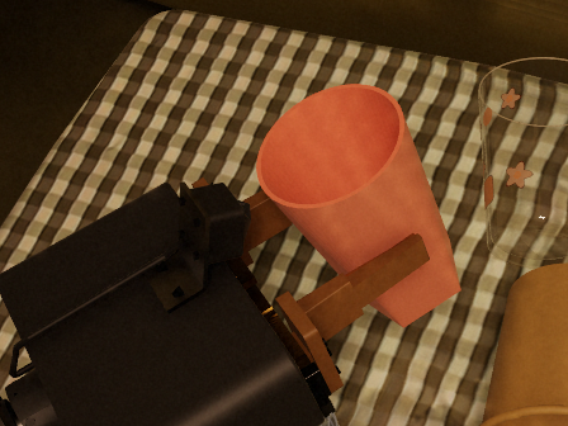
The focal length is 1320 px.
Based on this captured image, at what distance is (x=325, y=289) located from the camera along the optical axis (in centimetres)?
53.0

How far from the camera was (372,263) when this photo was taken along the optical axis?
0.538 m

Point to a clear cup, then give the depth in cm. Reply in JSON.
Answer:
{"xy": [543, 138], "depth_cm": 68.7}

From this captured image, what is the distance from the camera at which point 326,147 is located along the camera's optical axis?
0.573m

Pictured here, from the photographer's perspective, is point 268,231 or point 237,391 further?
point 268,231

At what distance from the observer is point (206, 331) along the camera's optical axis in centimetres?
51.8

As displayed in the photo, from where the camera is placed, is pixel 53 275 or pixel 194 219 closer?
pixel 194 219

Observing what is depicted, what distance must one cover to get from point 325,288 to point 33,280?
0.427 feet

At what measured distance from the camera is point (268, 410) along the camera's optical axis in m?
0.500

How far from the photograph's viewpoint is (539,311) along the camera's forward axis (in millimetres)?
627

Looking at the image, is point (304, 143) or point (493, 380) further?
point (493, 380)

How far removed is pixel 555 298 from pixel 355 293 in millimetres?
138

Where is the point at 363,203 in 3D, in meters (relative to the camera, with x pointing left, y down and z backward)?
(-0.031, -0.004, -0.517)

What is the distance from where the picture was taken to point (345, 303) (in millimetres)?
534

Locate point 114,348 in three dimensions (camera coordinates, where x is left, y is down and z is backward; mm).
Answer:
(67, 54, -527)

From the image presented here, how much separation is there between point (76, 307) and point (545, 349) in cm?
21.8

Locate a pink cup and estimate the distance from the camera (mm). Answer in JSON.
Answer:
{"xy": [355, 148], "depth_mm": 575}

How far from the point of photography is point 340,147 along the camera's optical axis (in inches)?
22.62

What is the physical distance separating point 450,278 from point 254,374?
0.398 feet
